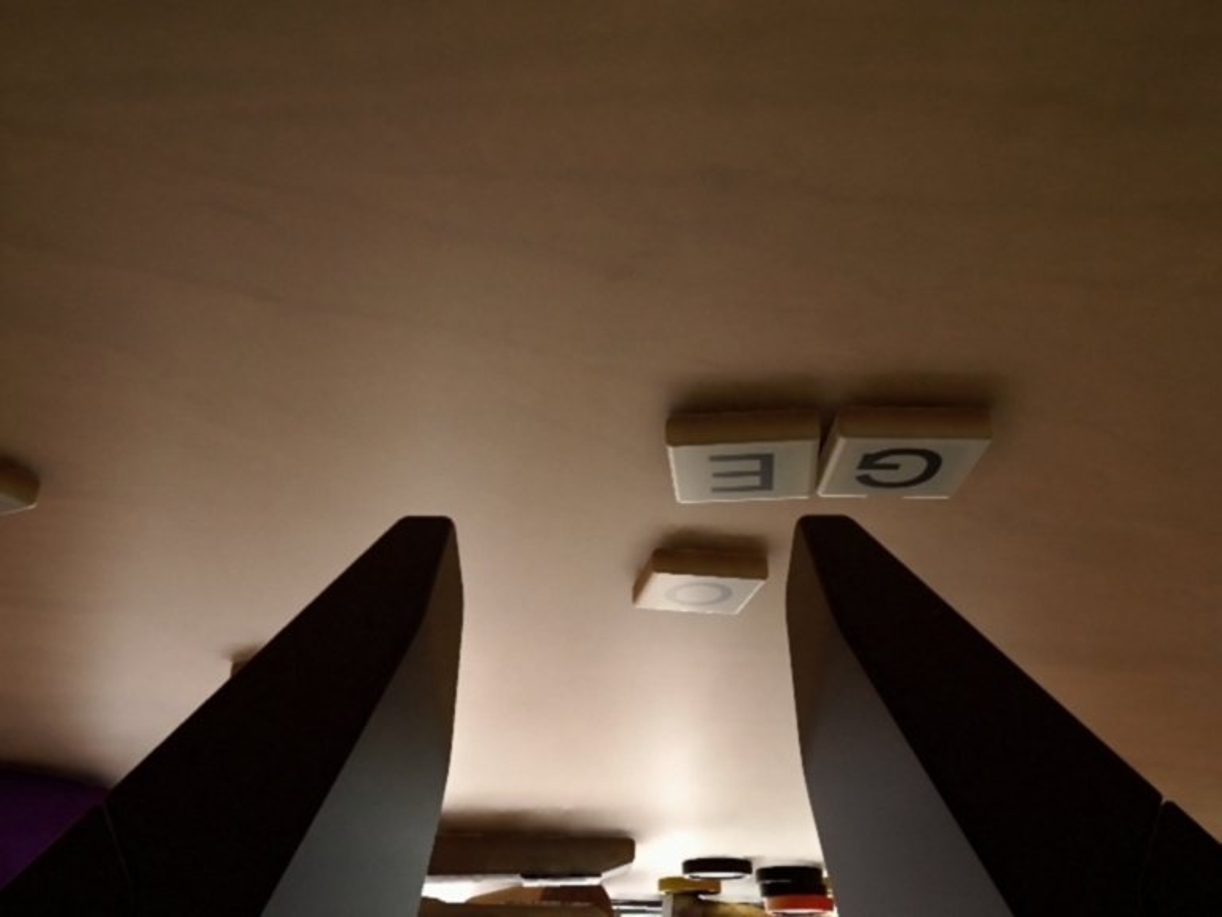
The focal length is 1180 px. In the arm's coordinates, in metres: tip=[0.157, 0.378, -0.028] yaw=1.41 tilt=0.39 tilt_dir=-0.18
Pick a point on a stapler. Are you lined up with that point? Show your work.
Stapler: at (471, 862)
Spot straight below the gripper: (625, 203)
Offset right in the picture ≈ -0.056 m
Offset up in the picture ≈ -0.376 m
Picture right, in the arm's axes = (cos(yaw), sin(yaw)) = (cos(1.41), sin(1.41)) = (0.160, 0.987)
Picture up, in the arm's axes = (-sin(yaw), cos(yaw)) = (-0.987, 0.160)
Move = offset right · picture right + offset up · picture up = -0.056 · (0.160, 0.987) + (-0.376) · (-0.987, 0.160) = (0.362, -0.115) m
Goal = tip + move = (0.157, 0.378) + (0.362, -0.115) = (0.519, 0.263) m
Length of the move = √(0.362² + (-0.115)²) = 0.380 m
Lined up (within 0.02 m)? 0.380 ≥ 0.02, so no
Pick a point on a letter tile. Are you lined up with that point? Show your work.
Letter tile: at (721, 575)
Spot straight below the gripper: (625, 203)
Offset right in the picture ≈ 0.015 m
Offset up in the picture ≈ -0.087 m
Picture right, in the arm's axes = (cos(yaw), sin(yaw)) = (cos(1.41), sin(1.41)) = (0.160, 0.987)
Picture up, in the arm's axes = (-sin(yaw), cos(yaw)) = (-0.987, 0.160)
Move = offset right · picture right + offset up · picture up = 0.015 · (0.160, 0.987) + (-0.087) · (-0.987, 0.160) = (0.088, 0.001) m
Goal = tip + move = (0.157, 0.378) + (0.088, 0.001) = (0.245, 0.379) m
Length of the move = √(0.088² + 0.001²) = 0.088 m
Lined up (within 0.02 m)? 0.088 ≥ 0.02, so no
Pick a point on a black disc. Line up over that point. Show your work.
Black disc: at (713, 865)
Spot straight below the gripper: (625, 203)
Offset right in the picture ≈ 0.040 m
Offset up in the picture ≈ -0.443 m
Picture right, in the arm's axes = (cos(yaw), sin(yaw)) = (cos(1.41), sin(1.41)) = (0.160, 0.987)
Picture up, in the arm's axes = (-sin(yaw), cos(yaw)) = (-0.987, 0.160)
Move = offset right · picture right + offset up · picture up = 0.040 · (0.160, 0.987) + (-0.443) · (-0.987, 0.160) = (0.444, -0.031) m
Goal = tip + move = (0.157, 0.378) + (0.444, -0.031) = (0.601, 0.347) m
Length of the move = √(0.444² + (-0.031)²) = 0.445 m
Lined up before the move (within 0.02 m)? 0.445 ≥ 0.02, so no
